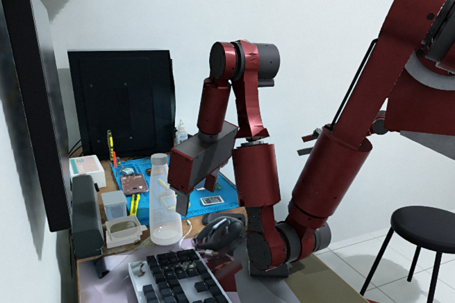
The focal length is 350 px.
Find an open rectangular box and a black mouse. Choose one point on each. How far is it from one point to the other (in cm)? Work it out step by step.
Open rectangular box: at (117, 225), depth ≈ 74.5 cm
Black mouse: at (218, 235), depth ≈ 71.1 cm
Gap in the image plane ≈ 22.0 cm
Depth gap = 74.5 - 71.1 = 3.4 cm
Straight-line distance = √(gap in the image plane² + depth gap²) = √(22.0² + 3.4²) = 22.3 cm
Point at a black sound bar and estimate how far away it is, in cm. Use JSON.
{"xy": [90, 236], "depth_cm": 67.0}
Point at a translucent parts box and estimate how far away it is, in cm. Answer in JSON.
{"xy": [119, 207], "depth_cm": 81.7}
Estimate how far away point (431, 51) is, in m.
0.375
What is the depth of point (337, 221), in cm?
217.7
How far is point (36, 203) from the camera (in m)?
0.543
